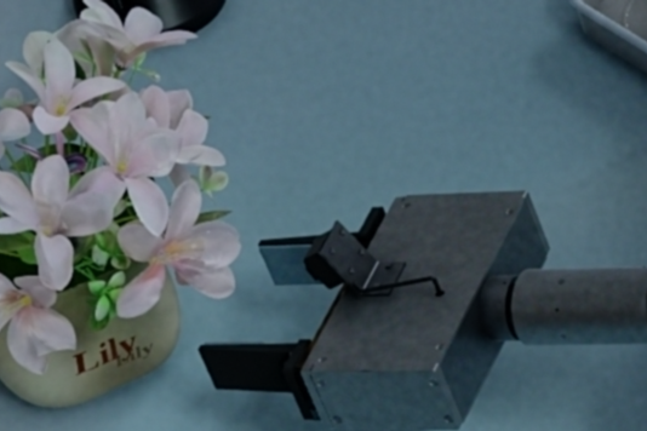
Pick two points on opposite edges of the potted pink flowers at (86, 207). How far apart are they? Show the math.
Real size ≈ 20.4 cm
Opposite edges: (25, 39), (146, 373)
Apparent size = sqrt((146 - 25)^2 + (373 - 39)^2) = 355 px
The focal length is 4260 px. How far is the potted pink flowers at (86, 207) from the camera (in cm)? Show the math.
Distance from the camera = focal length * real size / apparent size = 4260 * 20.4 / 355 = 244.8 cm
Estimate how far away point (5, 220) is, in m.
2.322
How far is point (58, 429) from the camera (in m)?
2.441
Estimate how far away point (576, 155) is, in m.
2.546
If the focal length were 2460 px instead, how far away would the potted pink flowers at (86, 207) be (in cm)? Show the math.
Distance from the camera = focal length * real size / apparent size = 2460 * 20.4 / 355 = 141.4 cm
